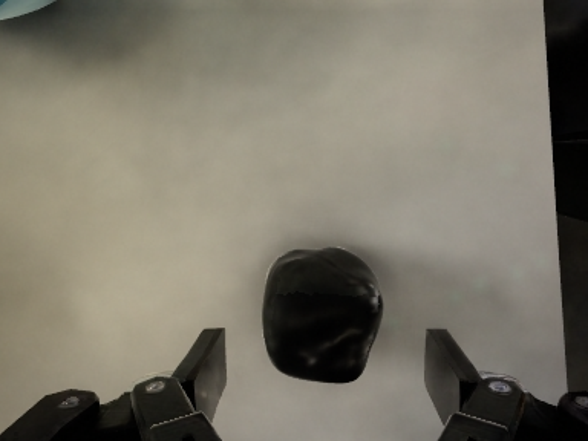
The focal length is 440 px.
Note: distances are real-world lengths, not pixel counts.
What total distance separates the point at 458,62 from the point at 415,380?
0.160 metres

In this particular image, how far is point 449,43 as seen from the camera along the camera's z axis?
197mm

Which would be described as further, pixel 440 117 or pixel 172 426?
pixel 440 117

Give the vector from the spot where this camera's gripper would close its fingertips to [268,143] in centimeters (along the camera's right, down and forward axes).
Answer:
(-2.3, -8.4, 4.7)

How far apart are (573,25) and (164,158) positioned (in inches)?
39.02

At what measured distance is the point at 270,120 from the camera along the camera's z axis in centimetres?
20.8

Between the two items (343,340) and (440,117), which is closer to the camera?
(343,340)

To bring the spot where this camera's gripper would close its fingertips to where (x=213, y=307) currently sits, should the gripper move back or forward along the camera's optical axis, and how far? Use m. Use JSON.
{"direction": "forward", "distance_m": 0.061}

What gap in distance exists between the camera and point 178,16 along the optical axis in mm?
203

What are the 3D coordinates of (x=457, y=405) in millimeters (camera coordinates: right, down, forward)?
(45, 51, 117)

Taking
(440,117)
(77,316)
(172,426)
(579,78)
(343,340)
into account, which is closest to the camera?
(172,426)

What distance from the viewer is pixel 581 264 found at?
0.953 metres

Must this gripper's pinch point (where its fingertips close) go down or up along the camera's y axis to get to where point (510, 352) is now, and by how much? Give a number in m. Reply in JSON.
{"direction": "down", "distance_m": 0.021}

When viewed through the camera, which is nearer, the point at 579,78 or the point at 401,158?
the point at 401,158

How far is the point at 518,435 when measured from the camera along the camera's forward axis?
0.101m

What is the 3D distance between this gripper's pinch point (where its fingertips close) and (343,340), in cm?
1.6

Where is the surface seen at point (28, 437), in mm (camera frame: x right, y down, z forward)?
(-55, 45, 94)

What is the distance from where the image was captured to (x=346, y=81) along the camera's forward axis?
20.3cm

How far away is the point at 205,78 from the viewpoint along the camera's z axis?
8.13 inches

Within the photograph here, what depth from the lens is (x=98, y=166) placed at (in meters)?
0.216

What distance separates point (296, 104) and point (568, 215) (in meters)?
0.456

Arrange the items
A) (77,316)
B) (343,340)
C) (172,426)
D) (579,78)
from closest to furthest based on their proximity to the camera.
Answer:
(172,426) → (343,340) → (77,316) → (579,78)

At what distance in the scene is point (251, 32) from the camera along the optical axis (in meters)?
0.202

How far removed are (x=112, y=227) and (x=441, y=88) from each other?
17.3 cm

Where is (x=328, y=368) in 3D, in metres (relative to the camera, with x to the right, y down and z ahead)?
(0.015, 0.061, 0.180)

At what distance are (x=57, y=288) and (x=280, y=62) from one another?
0.159 m

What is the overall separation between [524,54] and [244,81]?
0.131 meters
